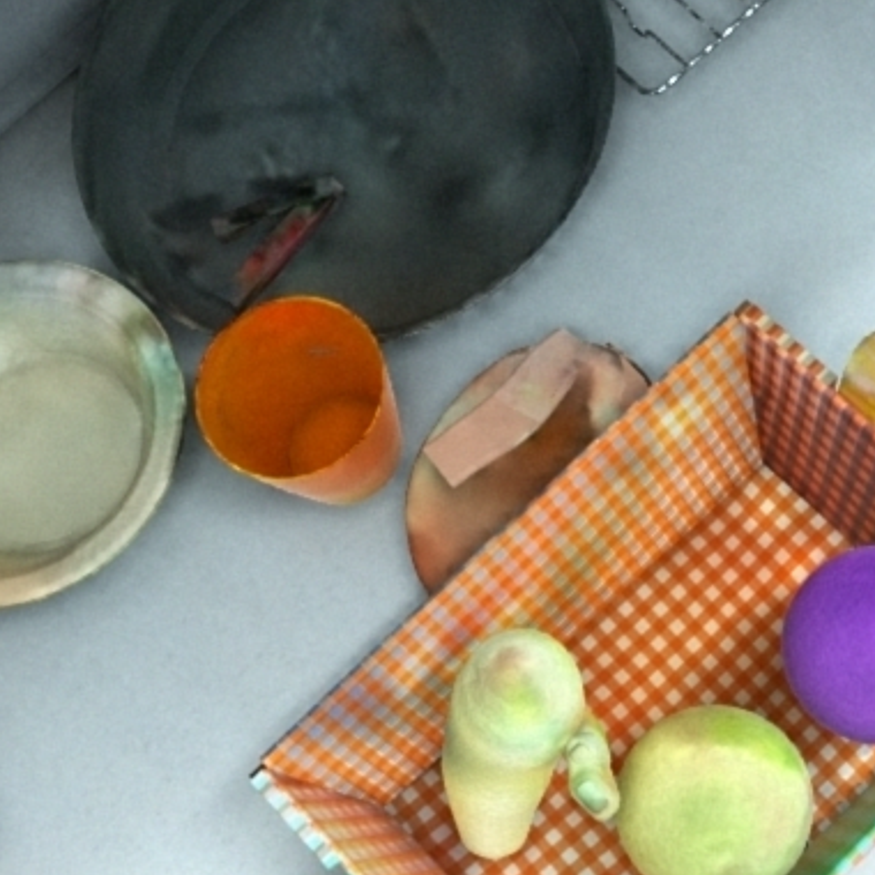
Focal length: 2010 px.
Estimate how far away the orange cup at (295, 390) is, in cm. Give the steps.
Real span: about 8.5 cm
Edges: (205, 354), (400, 432)
Apparent span = sqrt((400 - 205)^2 + (432 - 354)^2) = 210 px
Distance from the camera = focal length * real span / apparent span = 2010 * 8.5 / 210 = 81.4 cm
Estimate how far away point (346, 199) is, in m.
0.914
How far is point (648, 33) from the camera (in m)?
0.908
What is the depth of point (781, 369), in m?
0.776
